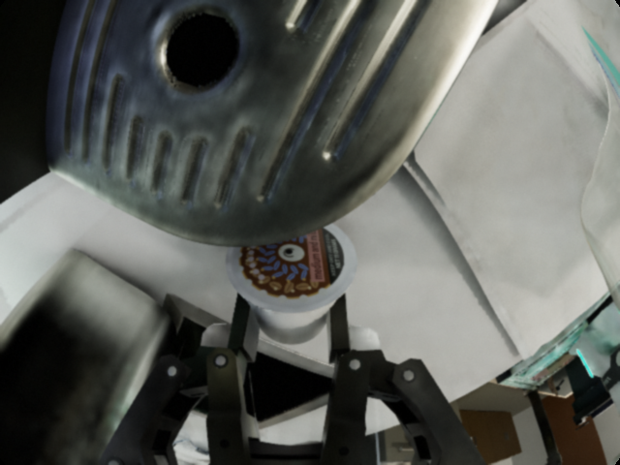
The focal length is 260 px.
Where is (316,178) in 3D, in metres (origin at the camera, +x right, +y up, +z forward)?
(0.002, 0.014, 0.066)

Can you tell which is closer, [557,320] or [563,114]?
[563,114]

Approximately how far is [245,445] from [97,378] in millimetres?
103

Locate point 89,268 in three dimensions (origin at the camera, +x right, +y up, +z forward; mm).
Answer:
(-152, -25, 136)

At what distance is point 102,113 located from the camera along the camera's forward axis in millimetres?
56

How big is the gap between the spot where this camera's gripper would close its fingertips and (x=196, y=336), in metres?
0.472

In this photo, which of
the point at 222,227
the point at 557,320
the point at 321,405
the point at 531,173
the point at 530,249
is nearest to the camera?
the point at 222,227

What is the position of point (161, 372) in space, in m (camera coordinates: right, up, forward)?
(-0.054, -0.050, 0.076)

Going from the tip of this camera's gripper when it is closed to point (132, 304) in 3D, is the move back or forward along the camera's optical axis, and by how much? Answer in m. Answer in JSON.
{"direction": "forward", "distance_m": 0.018}

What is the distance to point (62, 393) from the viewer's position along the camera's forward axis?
74mm

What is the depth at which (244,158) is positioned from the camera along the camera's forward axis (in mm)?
64

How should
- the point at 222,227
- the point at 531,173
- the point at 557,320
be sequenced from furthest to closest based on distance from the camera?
the point at 557,320 → the point at 531,173 → the point at 222,227

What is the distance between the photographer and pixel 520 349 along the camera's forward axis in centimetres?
17.5

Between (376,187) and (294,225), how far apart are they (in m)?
0.025

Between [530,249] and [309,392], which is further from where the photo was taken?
[309,392]

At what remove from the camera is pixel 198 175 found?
0.067m

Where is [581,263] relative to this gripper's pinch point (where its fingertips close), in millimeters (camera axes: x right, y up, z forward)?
(212, -2, 0)

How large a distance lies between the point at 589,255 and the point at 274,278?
222mm

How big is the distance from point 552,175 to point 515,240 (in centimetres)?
4.3

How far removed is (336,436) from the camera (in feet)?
0.201

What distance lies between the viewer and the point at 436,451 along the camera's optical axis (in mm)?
58

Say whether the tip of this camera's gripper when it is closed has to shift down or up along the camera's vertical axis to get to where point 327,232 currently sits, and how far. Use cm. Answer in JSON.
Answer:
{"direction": "up", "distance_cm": 2.2}

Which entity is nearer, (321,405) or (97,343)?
(97,343)

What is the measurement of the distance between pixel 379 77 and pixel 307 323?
85mm

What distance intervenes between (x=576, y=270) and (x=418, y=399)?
179 mm

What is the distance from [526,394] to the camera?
0.498m

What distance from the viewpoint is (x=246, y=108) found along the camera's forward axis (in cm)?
5.7
